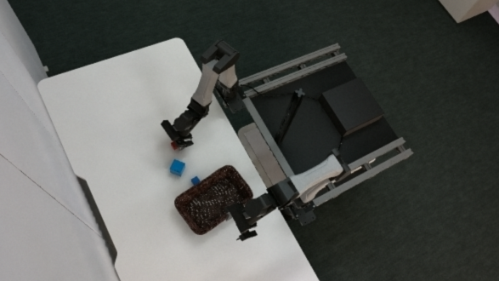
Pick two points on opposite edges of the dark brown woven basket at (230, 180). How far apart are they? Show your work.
Actual span ≈ 30.1 cm
Edges: (184, 220), (242, 177)
Apparent span = √((242 − 184)² + (220 − 177)²) = 72 px
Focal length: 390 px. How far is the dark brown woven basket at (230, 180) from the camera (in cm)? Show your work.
Depth = focal length × actual span / apparent span = 390 × 30.1 / 72 = 163.0 cm
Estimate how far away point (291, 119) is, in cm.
160.4
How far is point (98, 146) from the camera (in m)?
1.682
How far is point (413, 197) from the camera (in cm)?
273.2
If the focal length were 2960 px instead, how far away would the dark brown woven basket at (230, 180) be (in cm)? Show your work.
Depth = focal length × actual span / apparent span = 2960 × 30.1 / 72 = 1237.4 cm
